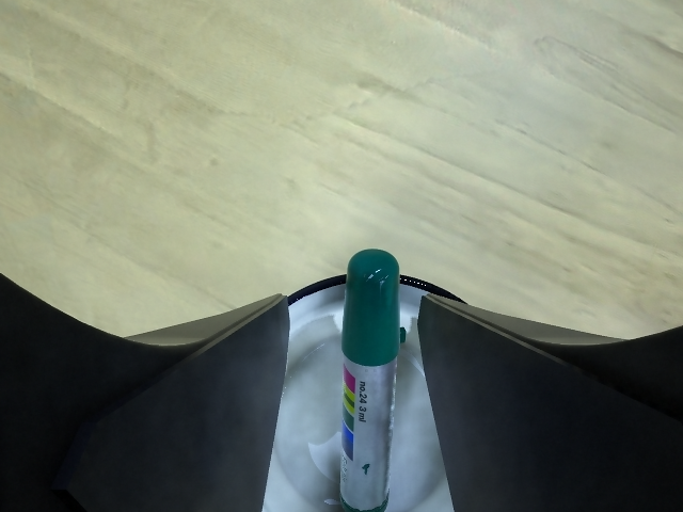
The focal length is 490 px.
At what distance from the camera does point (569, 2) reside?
11.27 inches

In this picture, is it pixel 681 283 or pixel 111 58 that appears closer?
pixel 681 283

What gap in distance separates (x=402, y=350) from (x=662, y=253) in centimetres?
14.2

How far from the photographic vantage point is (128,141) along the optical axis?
26.2 cm

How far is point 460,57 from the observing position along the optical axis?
0.276 metres

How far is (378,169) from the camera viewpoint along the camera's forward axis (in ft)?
0.846

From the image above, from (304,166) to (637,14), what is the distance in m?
0.215

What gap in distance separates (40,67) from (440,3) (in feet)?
0.759

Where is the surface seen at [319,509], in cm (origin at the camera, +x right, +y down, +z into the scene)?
(-0.9, 10.4, 20.0)

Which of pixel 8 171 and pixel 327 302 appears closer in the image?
pixel 327 302

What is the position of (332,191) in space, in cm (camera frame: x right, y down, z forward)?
(-0.5, -3.4, 25.4)

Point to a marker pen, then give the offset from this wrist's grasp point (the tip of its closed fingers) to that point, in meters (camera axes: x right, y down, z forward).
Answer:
(369, 450), offset (0.007, 0.054, 0.044)

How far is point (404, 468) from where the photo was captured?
0.683ft

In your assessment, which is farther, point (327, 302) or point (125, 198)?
point (125, 198)

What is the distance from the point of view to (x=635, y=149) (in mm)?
261

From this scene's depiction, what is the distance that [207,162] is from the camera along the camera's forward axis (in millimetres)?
259

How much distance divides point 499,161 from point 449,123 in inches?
1.34

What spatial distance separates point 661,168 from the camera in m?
0.258
